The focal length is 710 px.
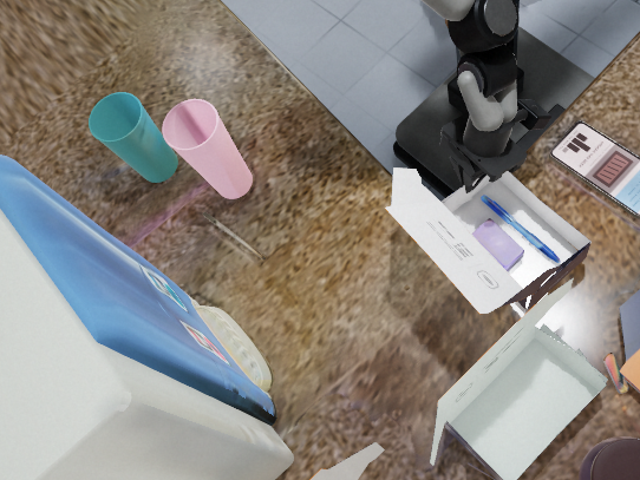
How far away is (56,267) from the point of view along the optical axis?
0.602 meters

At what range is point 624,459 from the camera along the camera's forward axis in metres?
0.790

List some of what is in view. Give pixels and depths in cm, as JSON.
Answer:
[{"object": "phone", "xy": [581, 152], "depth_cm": 102.4}, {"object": "pink tumbler", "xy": [185, 120], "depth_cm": 104.0}]

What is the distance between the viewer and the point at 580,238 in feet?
3.035

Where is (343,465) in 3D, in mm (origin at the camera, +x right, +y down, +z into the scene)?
(26, 259, 798)

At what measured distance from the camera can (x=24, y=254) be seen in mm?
606

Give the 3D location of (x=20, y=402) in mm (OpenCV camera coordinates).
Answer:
(-230, 126, 553)

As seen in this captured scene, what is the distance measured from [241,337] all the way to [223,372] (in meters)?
0.205

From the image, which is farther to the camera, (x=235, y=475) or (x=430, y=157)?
(x=430, y=157)

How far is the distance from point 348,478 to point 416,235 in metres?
0.306

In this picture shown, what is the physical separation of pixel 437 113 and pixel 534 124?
3.193 feet

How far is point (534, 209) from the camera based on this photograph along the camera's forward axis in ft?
3.237

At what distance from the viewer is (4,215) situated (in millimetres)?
632

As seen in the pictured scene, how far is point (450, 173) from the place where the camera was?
1.817 metres

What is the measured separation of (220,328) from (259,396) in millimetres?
137

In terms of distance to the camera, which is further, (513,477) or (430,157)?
(430,157)

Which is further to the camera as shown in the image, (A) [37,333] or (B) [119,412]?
(A) [37,333]

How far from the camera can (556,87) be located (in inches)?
72.07
